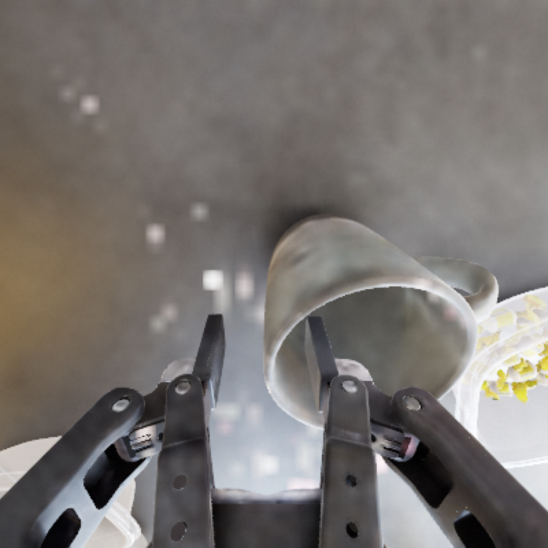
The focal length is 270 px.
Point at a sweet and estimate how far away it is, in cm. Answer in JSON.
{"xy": [525, 373], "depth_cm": 26.1}
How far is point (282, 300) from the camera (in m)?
0.115
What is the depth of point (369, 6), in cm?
14.1
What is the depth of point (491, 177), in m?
0.186
